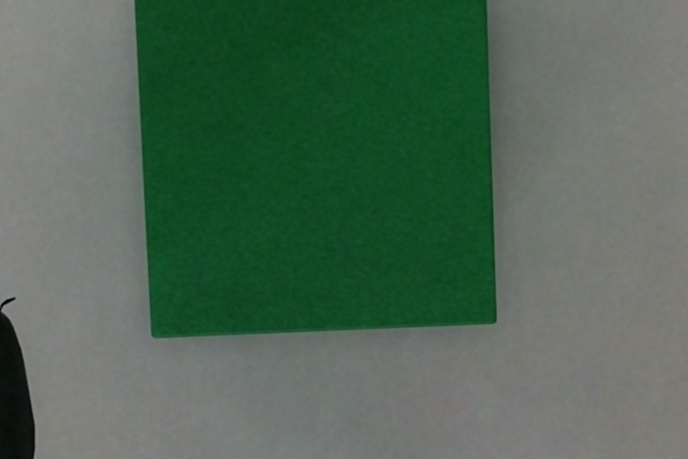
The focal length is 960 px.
the green cube forward offset from the gripper tips along the tool axis (cm): 2.9
remaining end effector advance to the spot at (458, 359) (cm): 6.0
gripper tip distance to the spot at (675, 297) (cm): 9.3
